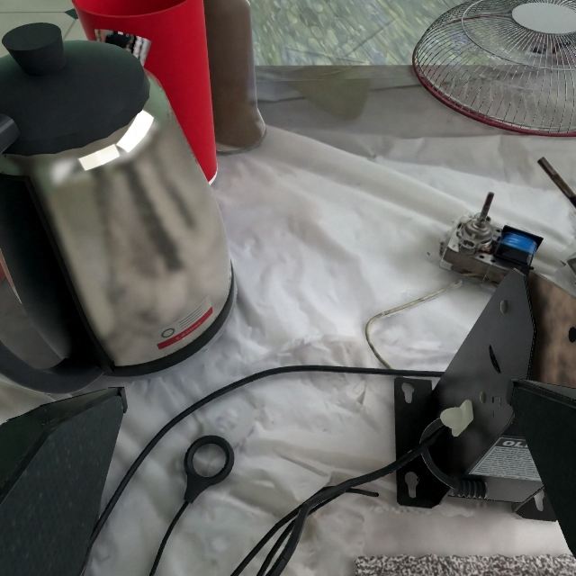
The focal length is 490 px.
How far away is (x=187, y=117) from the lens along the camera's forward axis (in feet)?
1.542

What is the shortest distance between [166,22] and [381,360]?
331 millimetres

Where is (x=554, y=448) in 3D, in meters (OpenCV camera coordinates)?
(0.047, 0.028, 0.086)

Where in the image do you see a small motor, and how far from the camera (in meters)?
(468, 240), 0.456 meters

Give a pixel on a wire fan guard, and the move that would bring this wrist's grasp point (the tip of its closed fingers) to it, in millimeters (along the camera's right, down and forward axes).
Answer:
[557, 22], offset (347, -370, 532)

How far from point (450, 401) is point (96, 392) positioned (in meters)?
0.291

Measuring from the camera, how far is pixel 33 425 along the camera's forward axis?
72 mm

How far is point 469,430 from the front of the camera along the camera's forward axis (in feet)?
0.968

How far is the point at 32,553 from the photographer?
0.218 feet

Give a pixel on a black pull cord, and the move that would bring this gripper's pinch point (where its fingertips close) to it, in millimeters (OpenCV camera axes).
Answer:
(196, 487), offset (-72, 123, 249)

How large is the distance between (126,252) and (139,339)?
0.273 ft

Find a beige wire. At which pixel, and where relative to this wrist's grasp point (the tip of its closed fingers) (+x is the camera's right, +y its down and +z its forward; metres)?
(387,311), offset (0.085, 0.000, 0.343)

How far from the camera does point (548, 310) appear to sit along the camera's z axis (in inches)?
8.41

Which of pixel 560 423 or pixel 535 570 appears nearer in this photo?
pixel 560 423

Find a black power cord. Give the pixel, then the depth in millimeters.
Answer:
[124,482], 357 millimeters

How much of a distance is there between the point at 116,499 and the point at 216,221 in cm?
21.7

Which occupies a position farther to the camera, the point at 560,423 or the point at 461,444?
the point at 461,444

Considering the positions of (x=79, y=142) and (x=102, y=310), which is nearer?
(x=79, y=142)

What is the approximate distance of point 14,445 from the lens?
0.068 metres

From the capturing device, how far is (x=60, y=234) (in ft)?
0.968

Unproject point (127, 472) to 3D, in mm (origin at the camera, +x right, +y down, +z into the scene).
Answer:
(-120, 138, 363)

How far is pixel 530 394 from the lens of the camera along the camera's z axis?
9.4cm

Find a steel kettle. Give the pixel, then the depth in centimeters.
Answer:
[99,185], 28.2 centimeters
